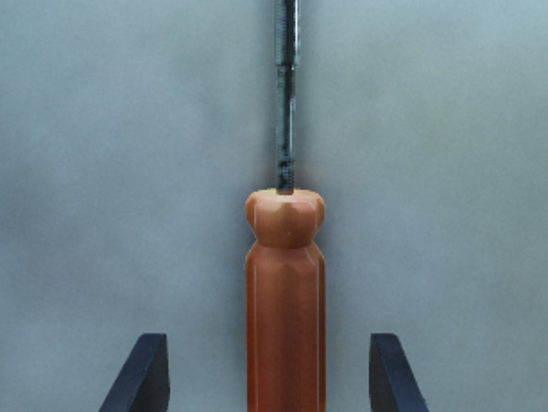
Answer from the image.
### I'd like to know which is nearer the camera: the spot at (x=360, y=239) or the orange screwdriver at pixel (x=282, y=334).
The orange screwdriver at pixel (x=282, y=334)

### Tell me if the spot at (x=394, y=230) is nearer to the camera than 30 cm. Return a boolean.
True

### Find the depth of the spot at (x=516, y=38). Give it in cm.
15.7 cm

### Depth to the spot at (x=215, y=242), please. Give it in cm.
17.2 cm

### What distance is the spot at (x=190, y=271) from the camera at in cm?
17.5 cm

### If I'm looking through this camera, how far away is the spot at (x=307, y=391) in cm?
15.4 cm

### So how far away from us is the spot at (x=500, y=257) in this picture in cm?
17.5 cm

